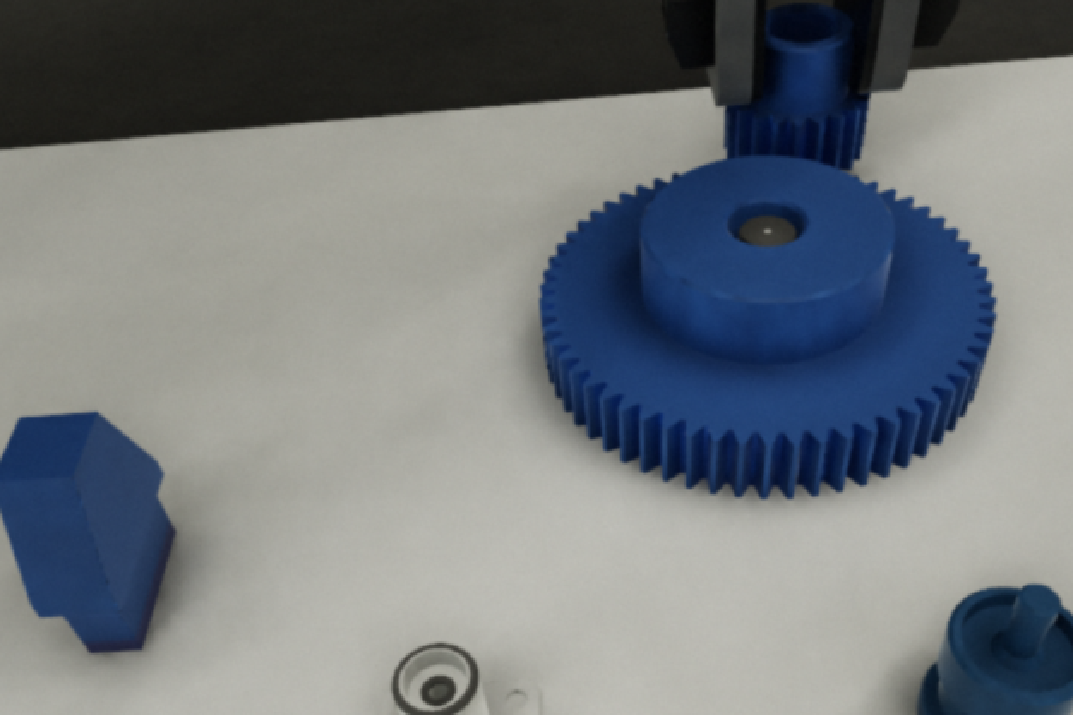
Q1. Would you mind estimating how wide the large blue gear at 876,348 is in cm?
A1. 6.0 centimetres.

